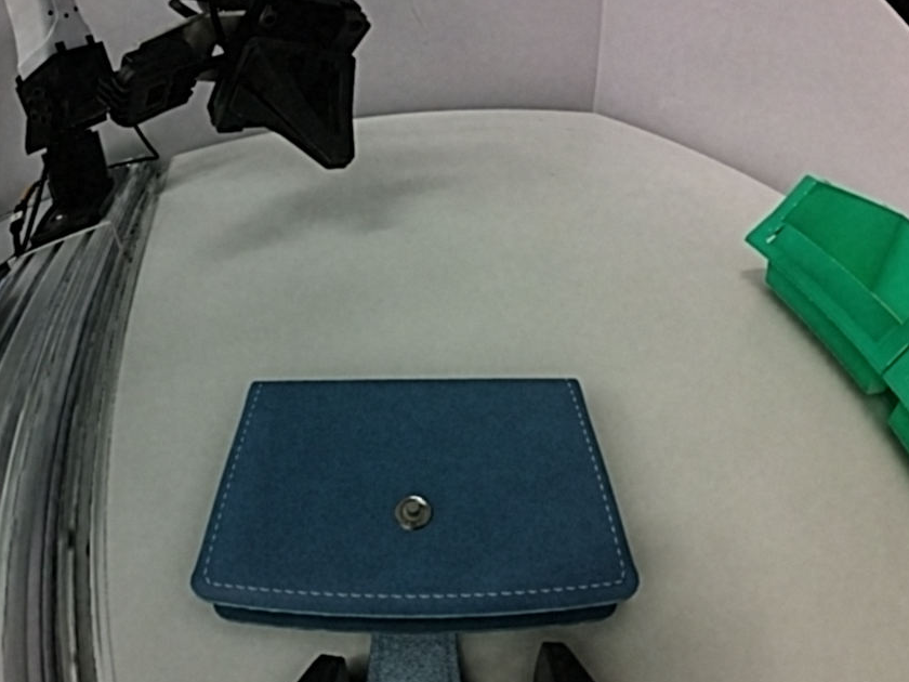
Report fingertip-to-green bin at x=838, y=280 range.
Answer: Around 25.6 cm to the green bin at x=838, y=280.
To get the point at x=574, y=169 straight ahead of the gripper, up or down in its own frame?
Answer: In the gripper's own frame, pointing straight at the point at x=574, y=169 requires the gripper to move up.
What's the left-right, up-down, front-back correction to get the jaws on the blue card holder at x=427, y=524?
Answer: 0.1 cm to the left, 2.5 cm up and 2.6 cm forward, relative to the hand.
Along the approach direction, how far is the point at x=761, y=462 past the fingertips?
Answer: 5.7 cm ahead.
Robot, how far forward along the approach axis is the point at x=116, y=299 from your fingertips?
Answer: About 18.8 cm.
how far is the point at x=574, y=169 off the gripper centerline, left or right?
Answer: Maybe 13.7 cm to the right.
